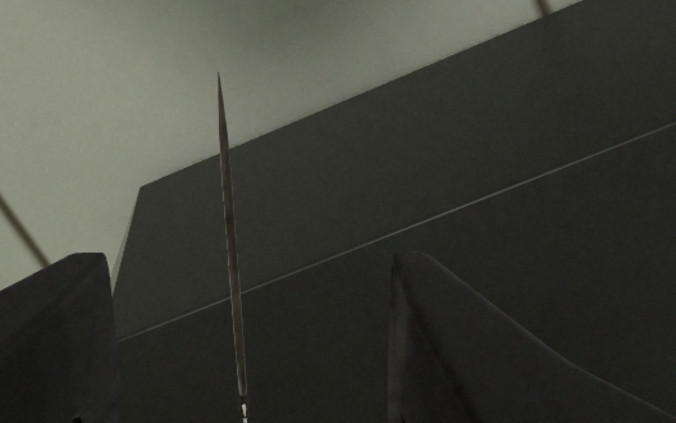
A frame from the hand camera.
Q: Estimate the distance that separates the sewing needle at (224,142) and the point at (94,286). In cm, please.
A: 1.9 cm
Q: Give me the range from the camera to the point at (411,398). In cm, please.
A: 7.9 cm
Q: For the log: distance between the point at (403,260) and the point at (411,398) in cm?
A: 1.6 cm
Q: How far is the point at (588,405) from the point at (28,422) in cm?
A: 3.5 cm
Q: Where along the depth axis is the sewing needle at (224,142), counting from the camera in cm?
A: 10.4 cm
Q: what's the real distance the point at (69,360) to the point at (117,371)
In cm, please.
A: 1.9 cm
